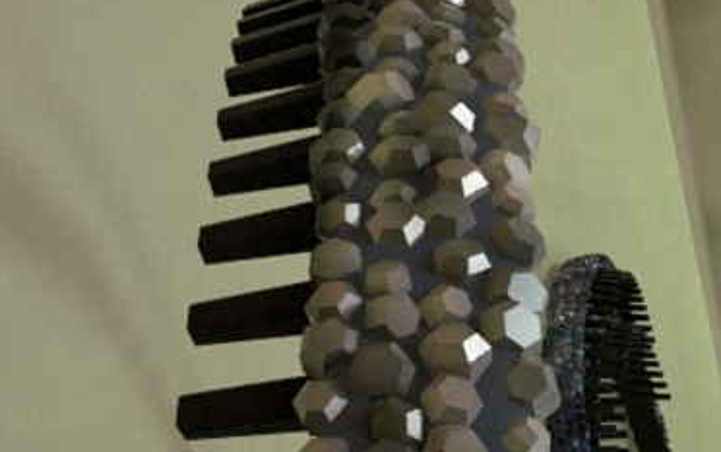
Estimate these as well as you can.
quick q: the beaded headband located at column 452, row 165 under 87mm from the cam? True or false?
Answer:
true
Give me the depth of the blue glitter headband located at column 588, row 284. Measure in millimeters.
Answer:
around 383mm
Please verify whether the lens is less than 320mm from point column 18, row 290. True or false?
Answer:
true
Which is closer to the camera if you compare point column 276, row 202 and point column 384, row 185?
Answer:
point column 384, row 185
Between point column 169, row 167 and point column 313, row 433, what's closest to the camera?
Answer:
point column 313, row 433
